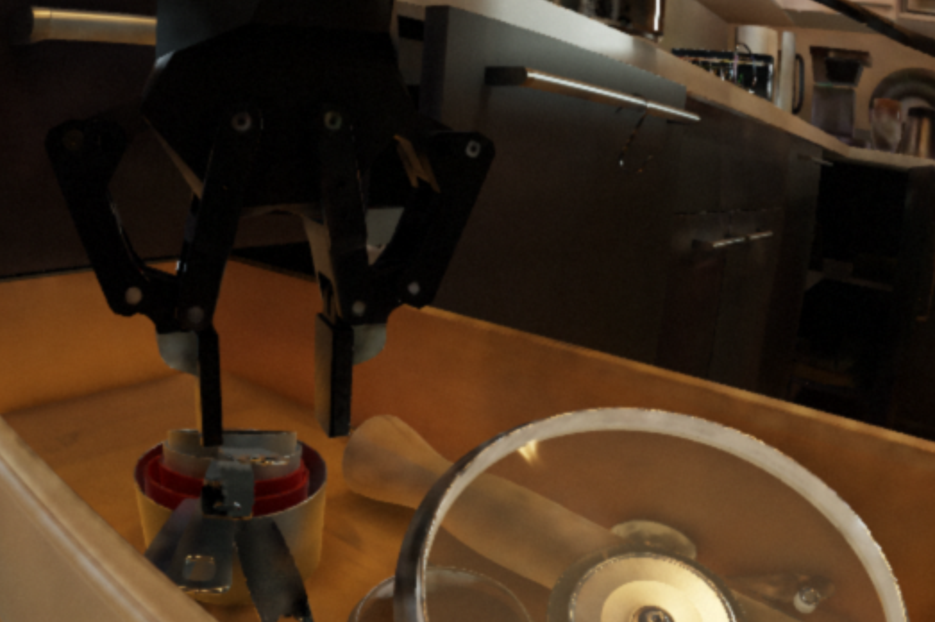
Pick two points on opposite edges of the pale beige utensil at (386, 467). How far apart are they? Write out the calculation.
Actual size ≈ 4.1 cm
Endpoints: (364, 495), (416, 432)
Size in the image = √((416 − 364)² + (495 − 432)²) = 82 px
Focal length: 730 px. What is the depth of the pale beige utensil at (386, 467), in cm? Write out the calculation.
Depth = focal length × actual size / size in the image = 730 × 4.1 / 82 = 36.5 cm
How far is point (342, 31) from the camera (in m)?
0.201
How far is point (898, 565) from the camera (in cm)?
24.9
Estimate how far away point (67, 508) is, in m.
0.175
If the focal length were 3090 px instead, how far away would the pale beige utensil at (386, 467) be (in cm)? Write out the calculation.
Depth = focal length × actual size / size in the image = 3090 × 4.1 / 82 = 154.5 cm
